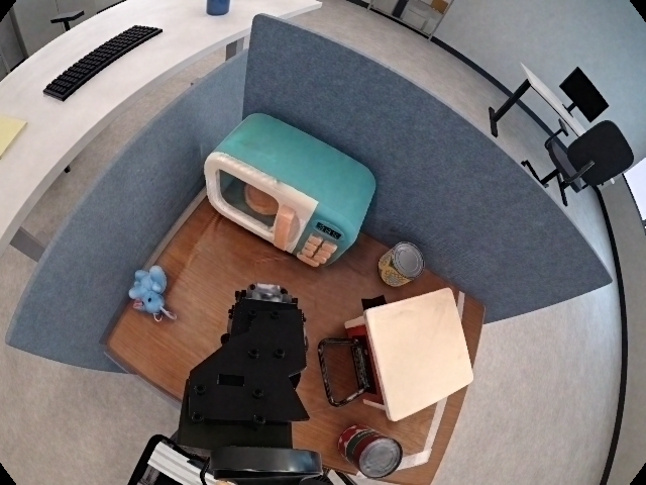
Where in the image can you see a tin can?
(360, 440)

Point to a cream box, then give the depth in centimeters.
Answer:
(419, 357), 30.9 centimeters

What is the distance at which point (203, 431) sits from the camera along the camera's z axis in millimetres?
79

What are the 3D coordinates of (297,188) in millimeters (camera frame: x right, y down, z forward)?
(-29, -61, 299)

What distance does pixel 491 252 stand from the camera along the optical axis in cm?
37.7

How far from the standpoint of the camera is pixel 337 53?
0.788 feet

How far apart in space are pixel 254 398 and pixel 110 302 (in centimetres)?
36.8

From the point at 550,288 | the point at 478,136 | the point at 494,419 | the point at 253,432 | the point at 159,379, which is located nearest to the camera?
the point at 253,432

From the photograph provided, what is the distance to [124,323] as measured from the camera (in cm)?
31.0

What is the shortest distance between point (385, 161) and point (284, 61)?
183mm

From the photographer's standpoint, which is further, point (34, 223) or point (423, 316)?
point (34, 223)

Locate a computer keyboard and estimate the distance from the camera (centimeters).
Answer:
[77,71], 36.6 centimeters

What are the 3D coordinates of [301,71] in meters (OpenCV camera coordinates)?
(-0.026, -0.204, 0.276)

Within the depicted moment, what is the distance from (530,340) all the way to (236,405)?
1964mm

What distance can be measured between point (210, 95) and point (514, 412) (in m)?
1.975

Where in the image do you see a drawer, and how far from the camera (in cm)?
[368, 368], 33.2 cm

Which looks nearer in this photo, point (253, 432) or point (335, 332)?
point (253, 432)

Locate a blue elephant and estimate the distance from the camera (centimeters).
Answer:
(146,281), 31.7 centimeters

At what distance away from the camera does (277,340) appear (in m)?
0.122

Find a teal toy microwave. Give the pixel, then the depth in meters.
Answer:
[332, 200], 0.308 meters

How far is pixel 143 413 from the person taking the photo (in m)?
0.710

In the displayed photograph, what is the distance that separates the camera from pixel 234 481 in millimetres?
68

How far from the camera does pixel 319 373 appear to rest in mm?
365
